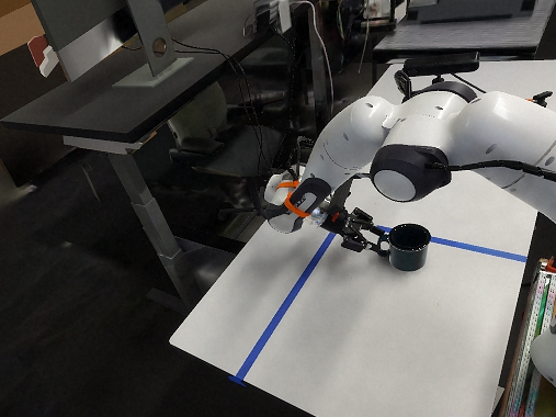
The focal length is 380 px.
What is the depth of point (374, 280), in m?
1.051
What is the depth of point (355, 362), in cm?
89.6
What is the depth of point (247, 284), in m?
1.151
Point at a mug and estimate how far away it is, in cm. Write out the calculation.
Position in the image: (408, 251)
Endpoints: (377, 240), (427, 251)
Span in pixels = sqrt((427 - 377)**2 + (251 - 240)**2) = 51 px
Physical span ~ 13.0 cm
Depth = focal length * physical span / span in pixels = 380 * 13.0 / 51 = 96.9 cm
